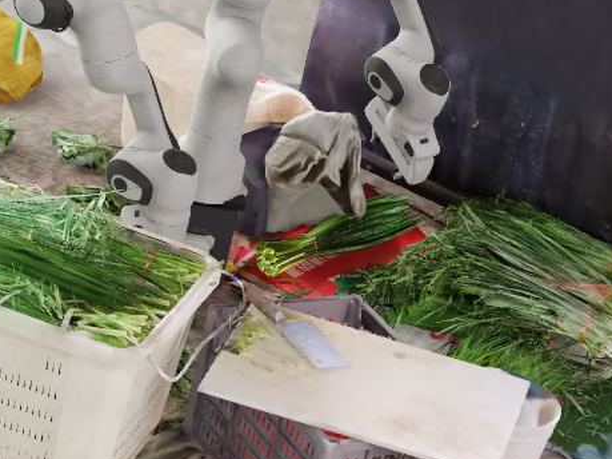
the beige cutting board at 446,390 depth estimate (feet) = 14.2
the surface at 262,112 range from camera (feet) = 17.5
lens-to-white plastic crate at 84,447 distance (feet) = 13.7
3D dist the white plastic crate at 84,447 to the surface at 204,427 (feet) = 1.4
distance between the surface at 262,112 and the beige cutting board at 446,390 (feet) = 3.9
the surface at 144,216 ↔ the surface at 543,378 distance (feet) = 2.9
